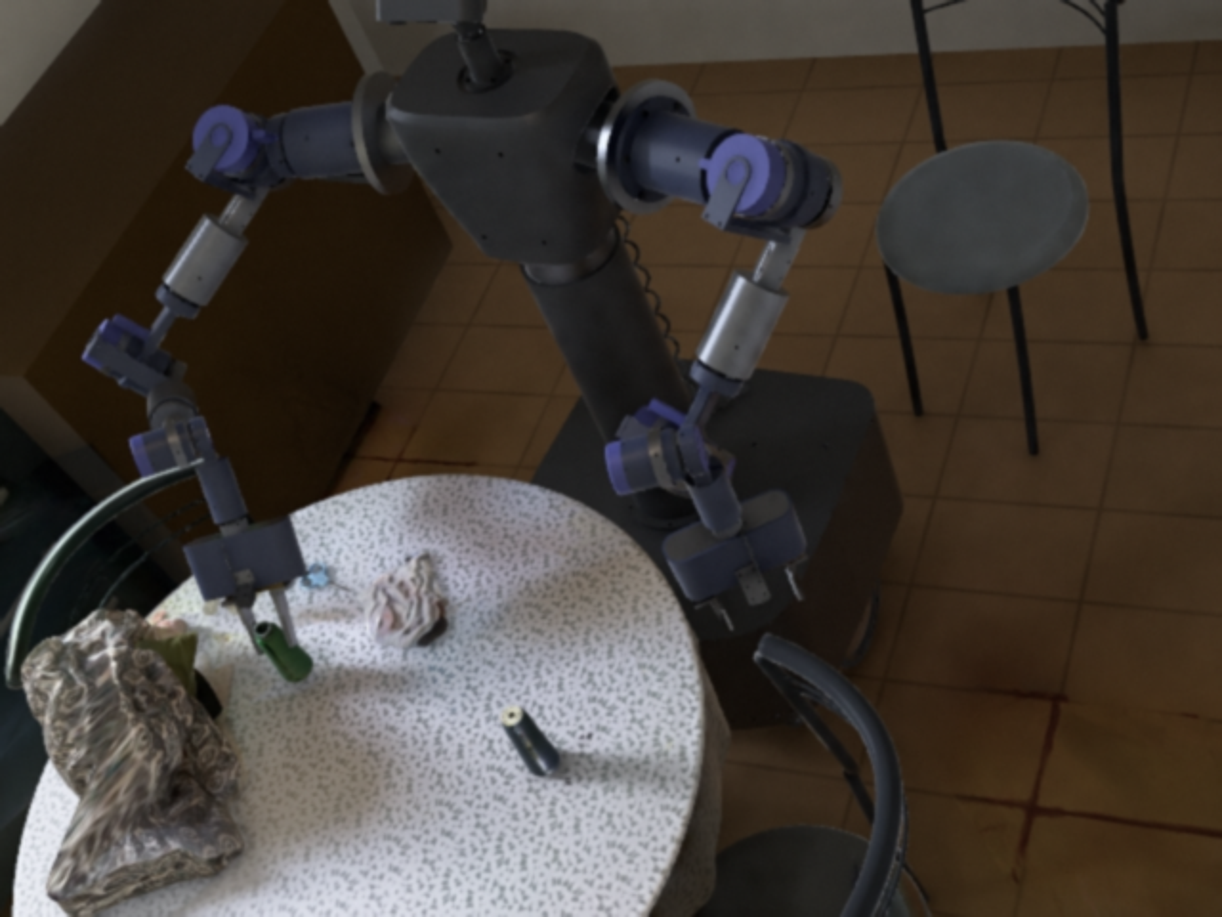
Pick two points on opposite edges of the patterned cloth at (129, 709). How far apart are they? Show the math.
True size ≈ 40.4 cm
Edge pixels: (118, 611), (150, 892)
Apparent size = sqrt((150 - 118)^2 + (892 - 611)^2) = 283 px
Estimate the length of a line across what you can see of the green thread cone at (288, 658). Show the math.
True size ≈ 11.1 cm
Edge pixels: (255, 625), (307, 677)
Apparent size = sqrt((307 - 255)^2 + (677 - 625)^2) = 74 px
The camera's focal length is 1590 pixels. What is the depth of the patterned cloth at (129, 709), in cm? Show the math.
Depth = focal length * true size / apparent size = 1590 * 40.4 / 283 = 227.0 cm
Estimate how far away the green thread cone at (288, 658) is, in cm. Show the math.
Depth = focal length * true size / apparent size = 1590 * 11.1 / 74 = 238.5 cm
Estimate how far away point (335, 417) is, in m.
3.675
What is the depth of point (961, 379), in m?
3.271
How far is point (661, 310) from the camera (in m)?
3.688
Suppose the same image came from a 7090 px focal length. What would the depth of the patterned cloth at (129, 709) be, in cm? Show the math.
Depth = focal length * true size / apparent size = 7090 * 40.4 / 283 = 1012.1 cm
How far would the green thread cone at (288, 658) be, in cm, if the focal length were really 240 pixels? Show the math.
Depth = focal length * true size / apparent size = 240 * 11.1 / 74 = 36.0 cm
